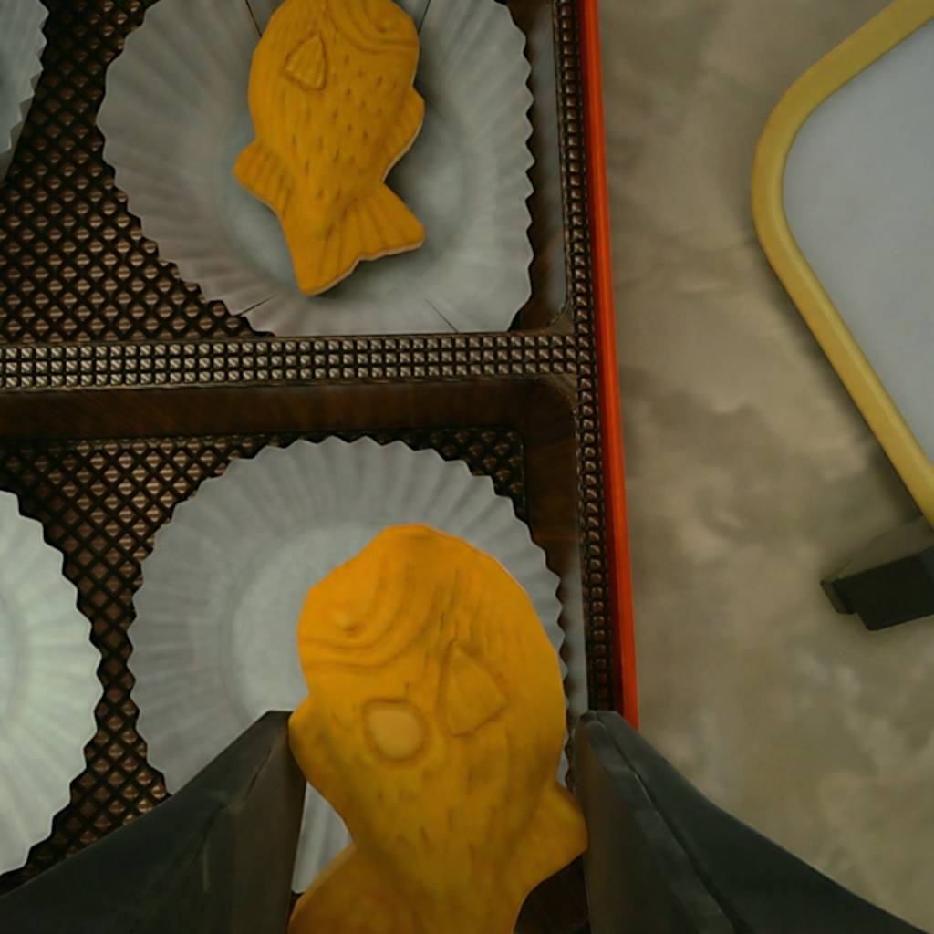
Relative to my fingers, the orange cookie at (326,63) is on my left.
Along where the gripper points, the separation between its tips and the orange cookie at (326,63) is 12.6 cm.
